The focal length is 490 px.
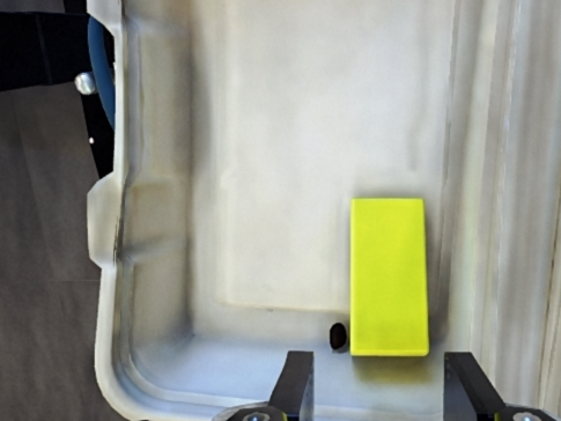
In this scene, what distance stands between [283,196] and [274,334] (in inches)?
2.32

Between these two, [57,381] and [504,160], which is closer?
[504,160]

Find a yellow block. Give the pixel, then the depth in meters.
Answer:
[396, 270], 0.183 meters

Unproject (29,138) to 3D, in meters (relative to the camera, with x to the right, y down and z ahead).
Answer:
(-0.548, -0.165, 1.198)

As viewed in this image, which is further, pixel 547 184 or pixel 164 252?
pixel 164 252

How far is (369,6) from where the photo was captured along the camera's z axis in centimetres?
18.0

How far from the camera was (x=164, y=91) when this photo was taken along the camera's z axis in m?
0.19

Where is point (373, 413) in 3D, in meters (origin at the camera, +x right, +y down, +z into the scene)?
(0.035, 0.073, 0.179)

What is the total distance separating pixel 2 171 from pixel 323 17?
1.23 meters

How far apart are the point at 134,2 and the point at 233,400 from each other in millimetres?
147

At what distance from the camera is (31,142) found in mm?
1201

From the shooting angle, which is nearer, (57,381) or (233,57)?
(233,57)

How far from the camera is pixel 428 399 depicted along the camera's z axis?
0.18m

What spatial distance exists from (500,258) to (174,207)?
124 mm

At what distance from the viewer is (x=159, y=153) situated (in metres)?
0.19

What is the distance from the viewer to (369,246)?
0.19 meters

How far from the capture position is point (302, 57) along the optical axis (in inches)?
7.42

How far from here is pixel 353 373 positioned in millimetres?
194
